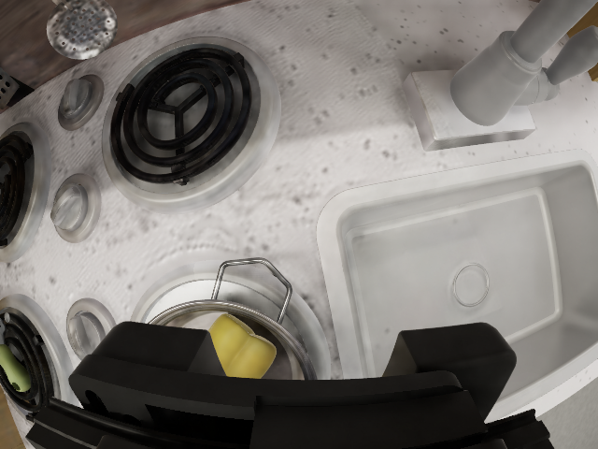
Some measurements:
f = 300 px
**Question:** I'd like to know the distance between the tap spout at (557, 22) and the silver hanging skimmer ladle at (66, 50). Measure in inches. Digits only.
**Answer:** 10.4

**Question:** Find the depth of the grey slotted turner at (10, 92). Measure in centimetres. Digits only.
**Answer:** 14.0

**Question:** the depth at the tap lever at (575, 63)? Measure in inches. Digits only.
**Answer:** 4.1

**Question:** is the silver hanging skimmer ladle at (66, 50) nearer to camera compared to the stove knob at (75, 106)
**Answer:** Yes

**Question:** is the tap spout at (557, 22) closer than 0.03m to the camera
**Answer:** No

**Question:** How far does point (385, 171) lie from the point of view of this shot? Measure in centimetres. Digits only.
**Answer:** 17.8

